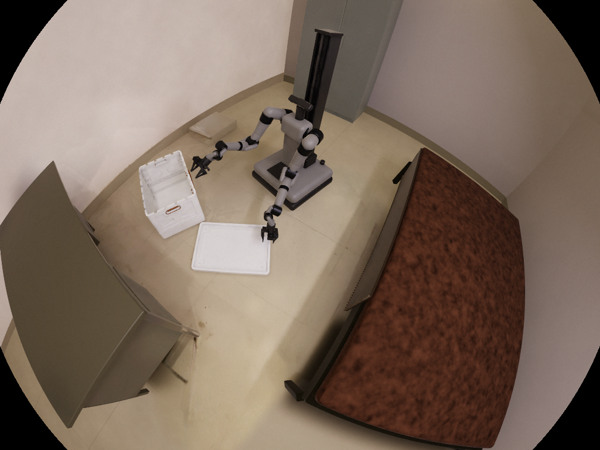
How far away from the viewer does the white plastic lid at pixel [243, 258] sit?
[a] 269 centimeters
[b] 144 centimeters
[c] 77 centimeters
[b] 144 centimeters
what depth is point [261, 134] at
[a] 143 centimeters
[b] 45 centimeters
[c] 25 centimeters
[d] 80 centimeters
[a] 143 centimeters
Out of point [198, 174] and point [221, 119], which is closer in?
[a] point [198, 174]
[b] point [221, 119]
[a] point [198, 174]
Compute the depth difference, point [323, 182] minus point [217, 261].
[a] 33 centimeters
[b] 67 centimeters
[a] 33 centimeters
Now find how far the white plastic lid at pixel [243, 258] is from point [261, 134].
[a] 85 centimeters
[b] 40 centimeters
[a] 85 centimeters
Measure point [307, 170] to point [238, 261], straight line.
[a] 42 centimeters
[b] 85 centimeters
[b] 85 centimeters
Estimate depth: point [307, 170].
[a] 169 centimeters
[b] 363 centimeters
[a] 169 centimeters
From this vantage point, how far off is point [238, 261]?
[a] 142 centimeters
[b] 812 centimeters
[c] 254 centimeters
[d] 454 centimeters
[a] 142 centimeters
